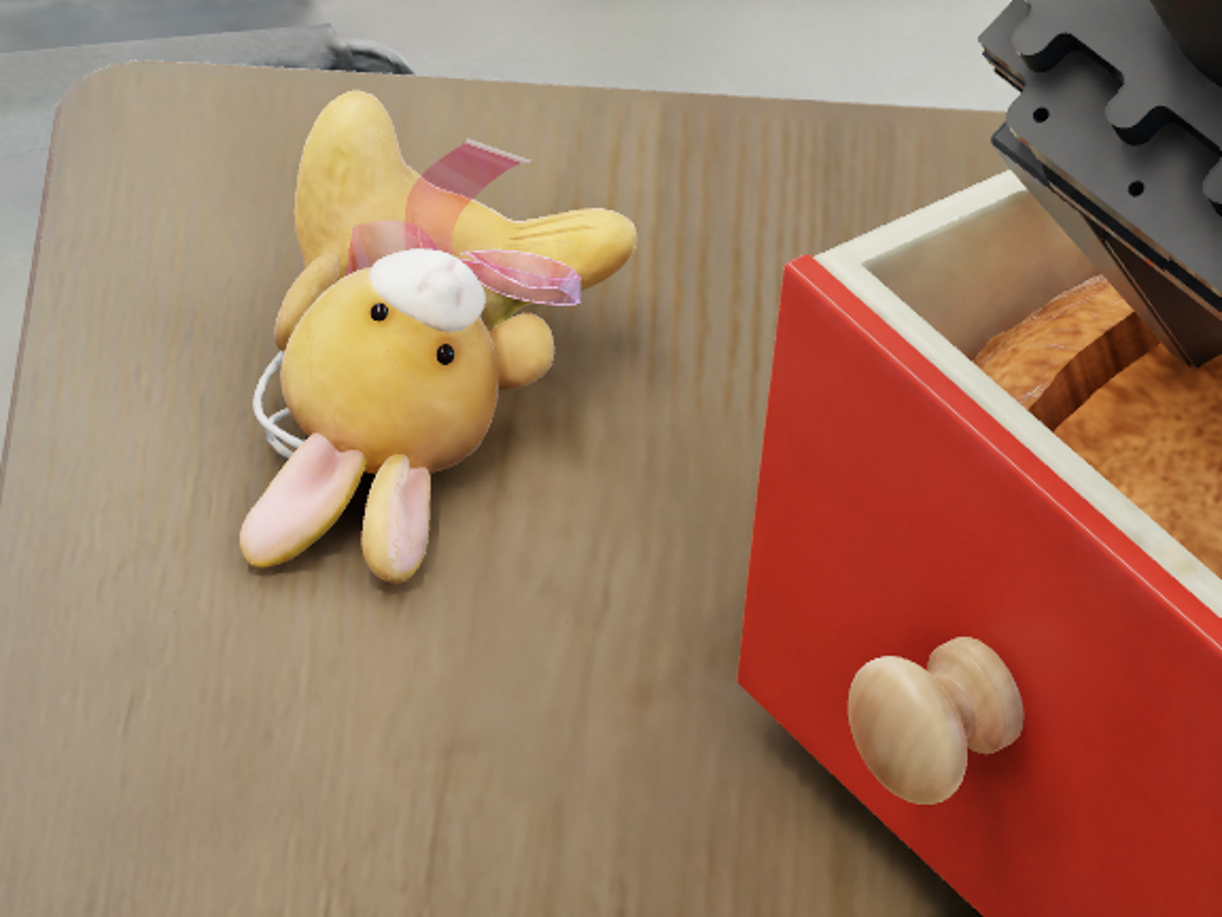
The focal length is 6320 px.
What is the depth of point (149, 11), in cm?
233.1
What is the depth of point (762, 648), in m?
1.006
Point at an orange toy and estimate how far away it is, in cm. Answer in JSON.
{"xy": [378, 355], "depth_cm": 105.3}
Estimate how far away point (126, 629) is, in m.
1.039
